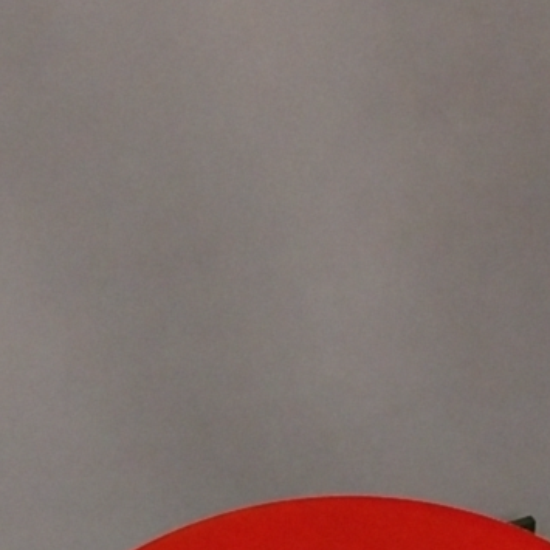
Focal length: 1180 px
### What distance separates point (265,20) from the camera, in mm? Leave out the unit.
390

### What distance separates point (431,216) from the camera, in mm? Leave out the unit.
446

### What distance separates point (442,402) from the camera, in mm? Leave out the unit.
492

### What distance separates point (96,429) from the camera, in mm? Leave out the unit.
442

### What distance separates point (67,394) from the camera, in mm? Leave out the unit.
431

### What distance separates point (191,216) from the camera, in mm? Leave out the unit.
413

